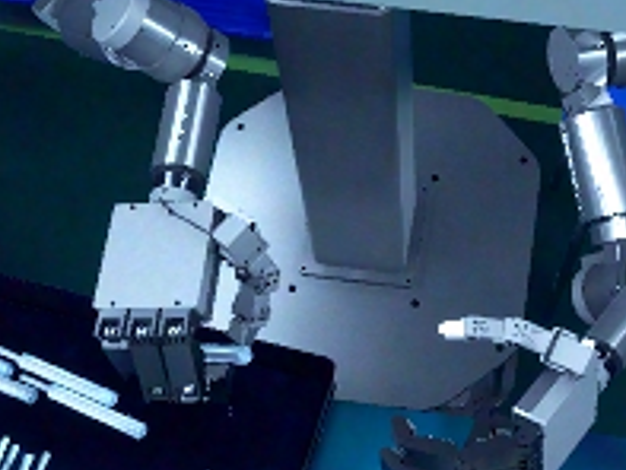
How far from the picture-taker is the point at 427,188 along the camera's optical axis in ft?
6.527

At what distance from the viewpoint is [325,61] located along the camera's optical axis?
58.01 inches

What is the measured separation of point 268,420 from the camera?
1372 mm

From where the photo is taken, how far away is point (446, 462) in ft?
3.626

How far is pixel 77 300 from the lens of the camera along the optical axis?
1406mm

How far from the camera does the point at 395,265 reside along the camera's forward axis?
1.901 m

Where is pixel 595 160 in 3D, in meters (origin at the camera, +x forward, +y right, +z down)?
(1.305, 0.292, -0.077)

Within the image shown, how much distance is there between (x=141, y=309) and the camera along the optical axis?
1.097 metres

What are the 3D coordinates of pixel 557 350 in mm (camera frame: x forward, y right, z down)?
(1138, 221, 104)

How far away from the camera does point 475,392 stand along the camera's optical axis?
2016 mm

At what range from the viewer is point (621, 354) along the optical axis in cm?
120.7

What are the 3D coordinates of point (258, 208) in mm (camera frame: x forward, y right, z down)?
(2012, -81, -41)
